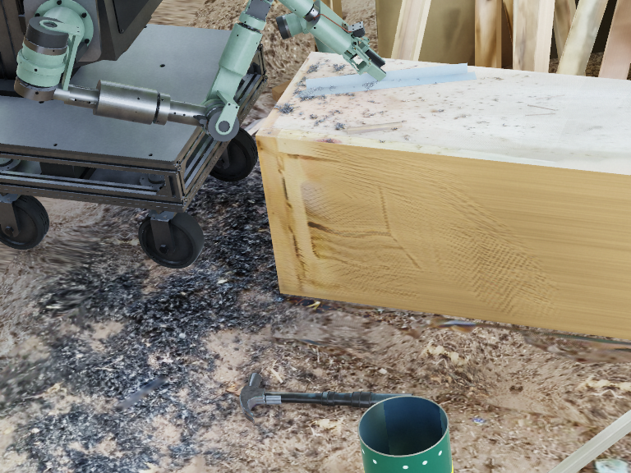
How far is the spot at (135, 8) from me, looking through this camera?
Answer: 4.53 m
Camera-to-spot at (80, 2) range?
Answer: 4.33 m
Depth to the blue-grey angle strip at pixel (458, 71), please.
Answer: 4.48 m
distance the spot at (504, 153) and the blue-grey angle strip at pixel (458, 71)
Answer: 0.34 m
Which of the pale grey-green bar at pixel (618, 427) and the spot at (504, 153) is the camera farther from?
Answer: the spot at (504, 153)
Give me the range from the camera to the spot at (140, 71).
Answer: 4.73 m
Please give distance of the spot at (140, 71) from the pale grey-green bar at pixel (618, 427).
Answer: 1.62 m
